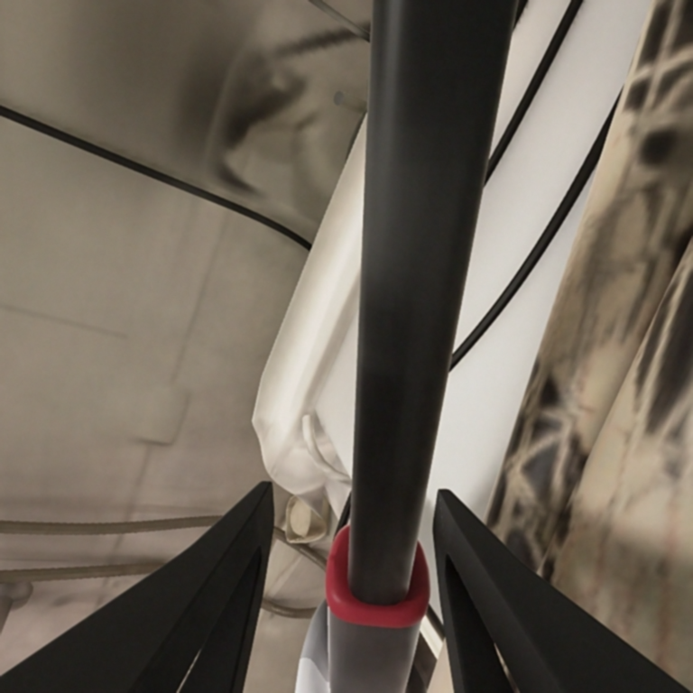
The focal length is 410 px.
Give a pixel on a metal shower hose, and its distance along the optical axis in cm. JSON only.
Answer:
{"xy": [68, 531], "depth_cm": 45.6}

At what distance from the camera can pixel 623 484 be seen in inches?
3.82

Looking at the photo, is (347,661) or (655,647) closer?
(655,647)

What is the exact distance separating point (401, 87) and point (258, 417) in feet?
1.125

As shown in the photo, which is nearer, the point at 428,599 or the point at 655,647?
the point at 655,647

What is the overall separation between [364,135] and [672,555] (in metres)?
0.319

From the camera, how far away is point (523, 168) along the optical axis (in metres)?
0.197

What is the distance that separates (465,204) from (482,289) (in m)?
0.132

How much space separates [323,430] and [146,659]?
10.72 inches

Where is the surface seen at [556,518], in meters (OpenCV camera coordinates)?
(0.059, 0.048, 0.116)

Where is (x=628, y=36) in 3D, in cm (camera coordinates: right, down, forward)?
(11.4, -12.6, 16.8)

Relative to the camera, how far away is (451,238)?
8.0cm

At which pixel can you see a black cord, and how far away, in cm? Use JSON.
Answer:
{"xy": [601, 136], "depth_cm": 16.5}

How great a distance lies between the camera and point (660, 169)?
0.112 meters

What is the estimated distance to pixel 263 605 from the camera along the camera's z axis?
0.605 meters

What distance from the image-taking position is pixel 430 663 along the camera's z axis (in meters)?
0.220

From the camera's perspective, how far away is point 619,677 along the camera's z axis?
0.155 ft

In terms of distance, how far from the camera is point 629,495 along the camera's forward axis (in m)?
0.095

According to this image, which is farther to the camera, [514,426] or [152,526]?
[152,526]
